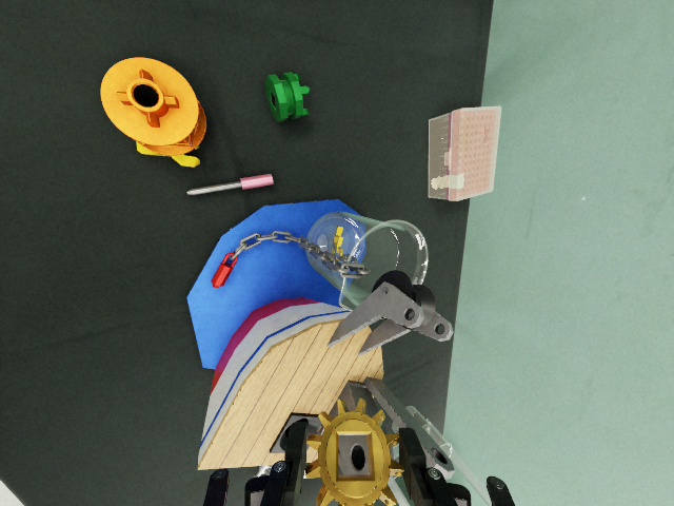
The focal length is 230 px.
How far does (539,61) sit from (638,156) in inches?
10.89

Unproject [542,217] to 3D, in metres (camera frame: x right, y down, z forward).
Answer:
(0.495, -0.085, 0.554)

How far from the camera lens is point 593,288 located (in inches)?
19.73

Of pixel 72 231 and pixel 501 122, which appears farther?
pixel 501 122

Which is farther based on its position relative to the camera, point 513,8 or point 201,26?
point 513,8

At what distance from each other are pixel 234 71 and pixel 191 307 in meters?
0.239

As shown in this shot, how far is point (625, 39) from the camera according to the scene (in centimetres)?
39.7

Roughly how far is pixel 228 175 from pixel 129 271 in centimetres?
13.2

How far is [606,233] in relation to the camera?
46.7cm

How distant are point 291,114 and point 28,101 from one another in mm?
193

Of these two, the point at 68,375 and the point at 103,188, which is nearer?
the point at 103,188

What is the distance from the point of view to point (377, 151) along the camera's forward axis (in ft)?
1.004

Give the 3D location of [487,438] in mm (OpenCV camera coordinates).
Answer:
(551, 678, 845)

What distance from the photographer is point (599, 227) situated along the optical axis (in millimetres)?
473

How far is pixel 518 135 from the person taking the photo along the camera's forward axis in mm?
562

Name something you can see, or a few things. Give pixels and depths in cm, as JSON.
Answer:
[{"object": "green spool-like coupling", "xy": [283, 98], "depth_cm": 20.9}, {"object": "chain", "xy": [362, 271], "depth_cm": 18.5}, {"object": "orange spool", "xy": [139, 101], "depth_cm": 16.7}, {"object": "pink pipette tip box", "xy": [469, 133], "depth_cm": 30.0}, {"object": "gear", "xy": [340, 487], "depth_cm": 10.1}, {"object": "pink-handled grey rod", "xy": [246, 185], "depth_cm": 23.6}]

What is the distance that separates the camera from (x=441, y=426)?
1.983ft

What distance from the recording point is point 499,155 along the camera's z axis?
60.8cm
